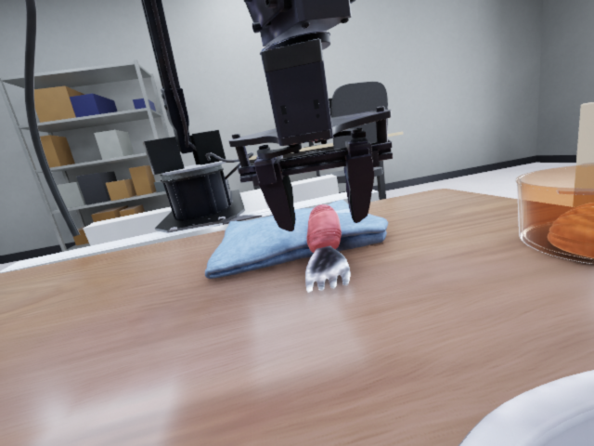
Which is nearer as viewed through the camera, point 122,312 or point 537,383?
point 537,383

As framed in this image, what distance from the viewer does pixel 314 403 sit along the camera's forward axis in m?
0.09

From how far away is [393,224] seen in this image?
0.27 m

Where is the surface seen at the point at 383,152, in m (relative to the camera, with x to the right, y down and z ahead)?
(0.055, -0.044, 0.179)

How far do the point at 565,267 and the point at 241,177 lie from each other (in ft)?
0.62

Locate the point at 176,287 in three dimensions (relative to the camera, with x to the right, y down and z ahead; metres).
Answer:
(-0.087, 0.047, 0.204)

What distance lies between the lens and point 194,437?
0.09 m

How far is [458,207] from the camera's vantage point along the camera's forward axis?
0.28 meters

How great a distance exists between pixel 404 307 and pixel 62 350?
177 mm

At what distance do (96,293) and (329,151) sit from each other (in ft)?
0.67

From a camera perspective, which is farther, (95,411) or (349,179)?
(349,179)

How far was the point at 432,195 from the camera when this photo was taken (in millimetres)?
355

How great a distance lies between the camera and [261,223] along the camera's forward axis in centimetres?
26.2

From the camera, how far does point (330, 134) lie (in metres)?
0.15

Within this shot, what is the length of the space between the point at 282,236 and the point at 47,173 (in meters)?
0.55

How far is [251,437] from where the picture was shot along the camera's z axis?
0.09 m

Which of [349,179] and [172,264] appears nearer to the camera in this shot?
[349,179]
